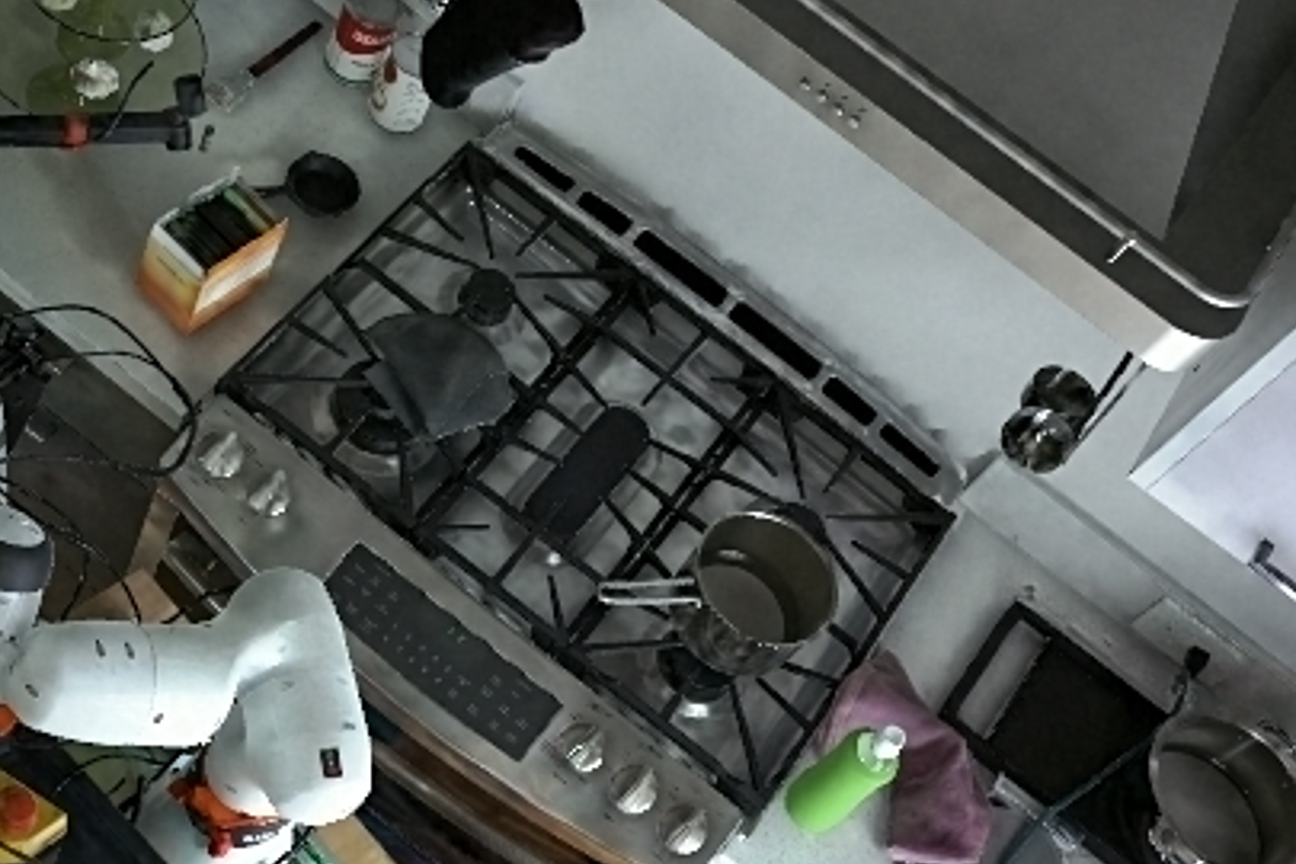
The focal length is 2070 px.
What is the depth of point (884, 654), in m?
2.42
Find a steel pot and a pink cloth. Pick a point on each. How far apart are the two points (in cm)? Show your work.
Steel pot: at (1182, 820), depth: about 243.3 cm
Pink cloth: at (955, 808), depth: about 229.4 cm
Gap in the image plane: about 30.6 cm
Depth gap = 243.3 - 229.4 = 13.9 cm
Straight-line distance = sqrt(gap in the image plane^2 + depth gap^2) = sqrt(30.6^2 + 13.9^2) = 33.6 cm
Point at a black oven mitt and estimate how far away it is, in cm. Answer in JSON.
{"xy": [478, 33], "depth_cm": 212.7}
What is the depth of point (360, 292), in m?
2.52
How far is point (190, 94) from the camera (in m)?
1.97
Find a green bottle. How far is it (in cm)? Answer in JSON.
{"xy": [859, 753], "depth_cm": 218.6}
